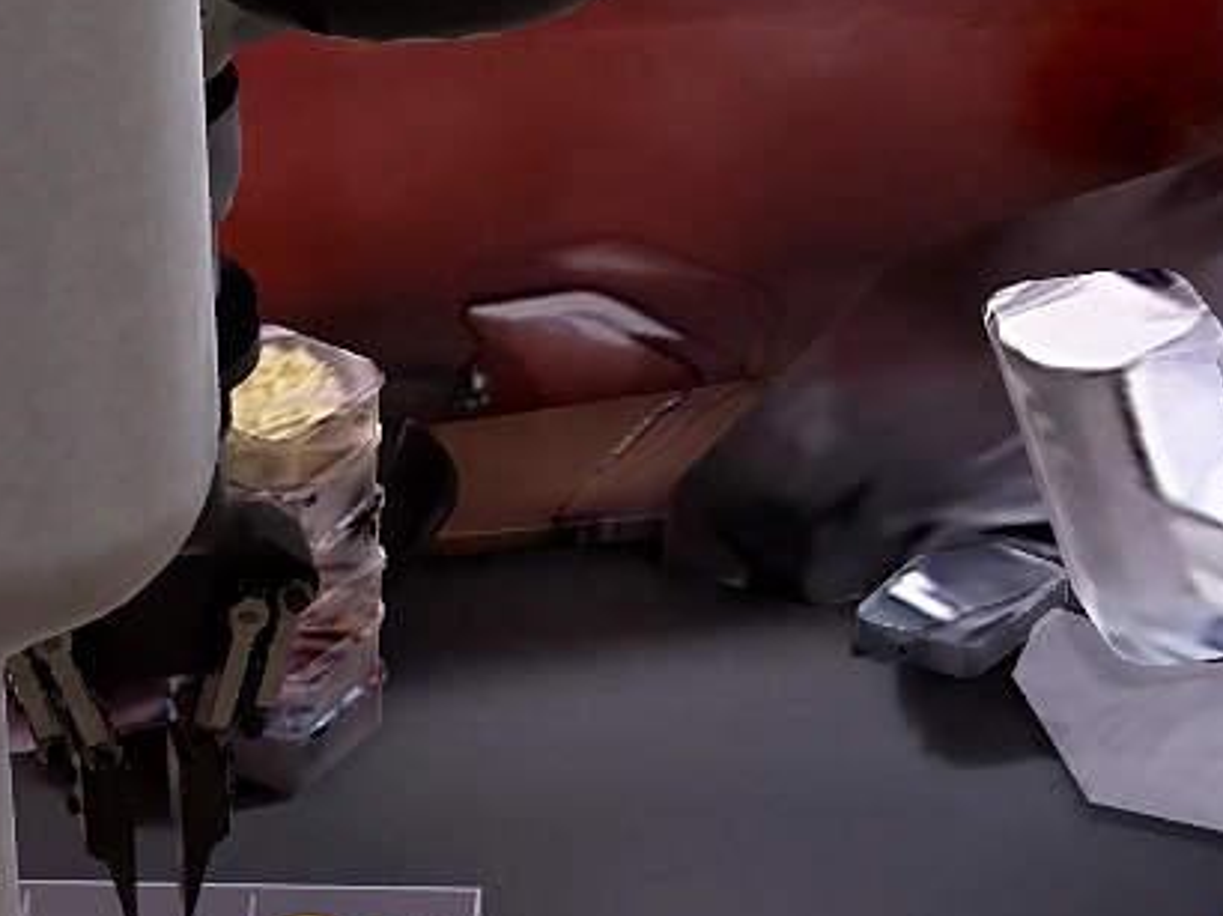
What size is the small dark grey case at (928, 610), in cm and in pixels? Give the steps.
Actual span ≈ 6.5 cm
Edges: (856, 610), (1049, 610)
Apparent span = 1049 − 856 = 193 px
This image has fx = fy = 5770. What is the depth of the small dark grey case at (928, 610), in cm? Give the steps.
Depth = focal length × actual span / apparent span = 5770 × 6.5 / 193 = 194.3 cm
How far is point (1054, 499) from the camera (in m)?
1.84
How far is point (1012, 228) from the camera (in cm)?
194.5
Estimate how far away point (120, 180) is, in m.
1.12
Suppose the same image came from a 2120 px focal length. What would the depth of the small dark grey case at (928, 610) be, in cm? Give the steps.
Depth = focal length × actual span / apparent span = 2120 × 6.5 / 193 = 71.4 cm
